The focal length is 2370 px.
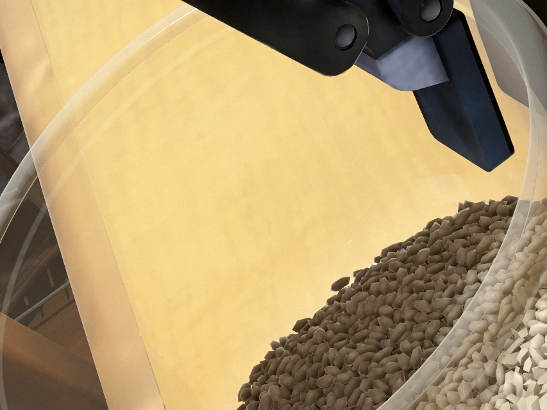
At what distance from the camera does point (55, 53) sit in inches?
41.42

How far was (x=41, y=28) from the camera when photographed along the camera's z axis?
107.2 cm

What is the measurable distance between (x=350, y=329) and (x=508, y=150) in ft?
0.22

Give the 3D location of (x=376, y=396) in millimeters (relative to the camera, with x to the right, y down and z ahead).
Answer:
(22, 40, 499)

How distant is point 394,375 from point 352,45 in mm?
89

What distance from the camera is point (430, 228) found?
1.753 ft

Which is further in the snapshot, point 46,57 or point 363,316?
point 46,57

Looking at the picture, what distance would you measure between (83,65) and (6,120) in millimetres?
1325

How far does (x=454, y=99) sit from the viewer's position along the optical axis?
46.9 centimetres

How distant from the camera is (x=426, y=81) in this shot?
1.516 feet

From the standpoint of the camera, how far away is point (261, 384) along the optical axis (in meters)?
0.53

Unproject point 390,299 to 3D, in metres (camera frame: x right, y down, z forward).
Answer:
(0.026, 0.021, 0.519)

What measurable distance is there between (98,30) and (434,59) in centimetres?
59.4

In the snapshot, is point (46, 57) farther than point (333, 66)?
Yes

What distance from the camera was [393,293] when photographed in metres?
0.52

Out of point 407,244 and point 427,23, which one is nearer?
point 427,23

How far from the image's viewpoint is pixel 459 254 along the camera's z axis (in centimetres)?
51.5

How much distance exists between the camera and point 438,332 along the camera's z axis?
503mm

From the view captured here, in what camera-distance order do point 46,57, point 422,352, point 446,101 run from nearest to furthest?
point 446,101
point 422,352
point 46,57

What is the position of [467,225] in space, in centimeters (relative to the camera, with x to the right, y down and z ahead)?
(4.3, 0.4, 52.7)

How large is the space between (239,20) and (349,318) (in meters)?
0.12

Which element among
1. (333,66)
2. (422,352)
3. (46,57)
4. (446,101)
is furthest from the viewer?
(46,57)

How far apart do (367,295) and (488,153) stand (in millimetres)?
63
